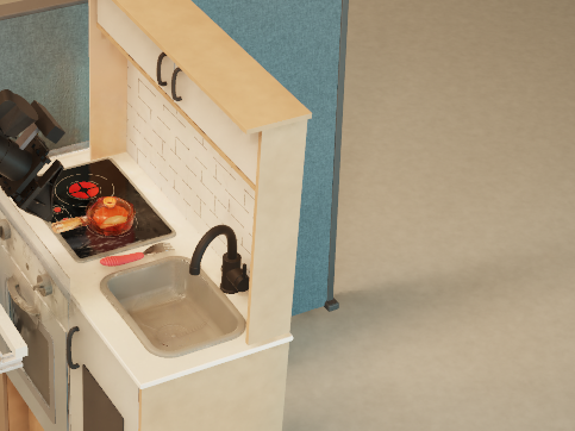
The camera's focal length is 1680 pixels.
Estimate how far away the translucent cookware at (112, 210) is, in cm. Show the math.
Real size ≈ 8.3 cm
Edges: (85, 210), (133, 210)
Apparent size = 133 - 85 = 48 px
Depth = focal length * real size / apparent size = 1680 * 8.3 / 48 = 290.5 cm
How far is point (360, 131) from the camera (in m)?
4.605
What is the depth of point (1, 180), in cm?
282.3
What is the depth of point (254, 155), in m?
2.590
